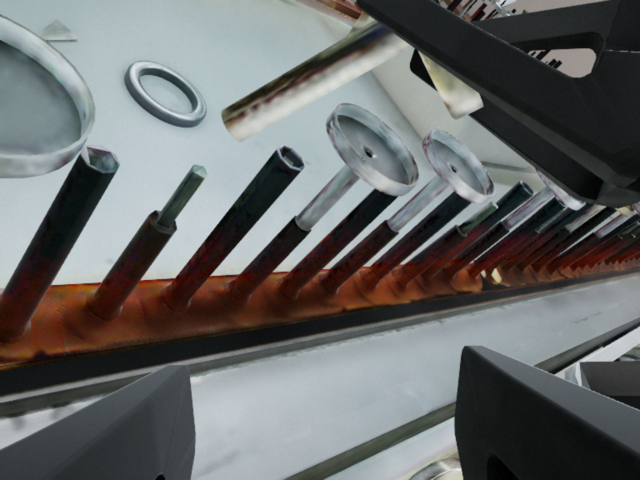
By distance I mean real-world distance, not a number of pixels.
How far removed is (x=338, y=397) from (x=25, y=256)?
0.919 feet

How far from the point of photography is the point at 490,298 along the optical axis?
0.707 metres

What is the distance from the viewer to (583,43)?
0.636 ft

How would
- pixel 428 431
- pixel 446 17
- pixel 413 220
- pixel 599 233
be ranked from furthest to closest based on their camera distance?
1. pixel 599 233
2. pixel 413 220
3. pixel 428 431
4. pixel 446 17

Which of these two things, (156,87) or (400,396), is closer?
(400,396)

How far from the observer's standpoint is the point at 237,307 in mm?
407

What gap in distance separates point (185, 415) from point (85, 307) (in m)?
0.280

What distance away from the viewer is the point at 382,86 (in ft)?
3.371

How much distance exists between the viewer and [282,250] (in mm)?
373

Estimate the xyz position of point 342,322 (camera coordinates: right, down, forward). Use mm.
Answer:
(19, 72, 489)

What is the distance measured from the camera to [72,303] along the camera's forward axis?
0.325 meters

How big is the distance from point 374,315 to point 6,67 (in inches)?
15.60

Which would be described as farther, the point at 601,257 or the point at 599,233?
the point at 601,257

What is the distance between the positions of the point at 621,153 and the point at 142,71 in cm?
53.7

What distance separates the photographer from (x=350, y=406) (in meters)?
0.459

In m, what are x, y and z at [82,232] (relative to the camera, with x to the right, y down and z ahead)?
(-0.170, -0.005, 0.401)

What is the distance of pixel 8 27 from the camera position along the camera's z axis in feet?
0.611
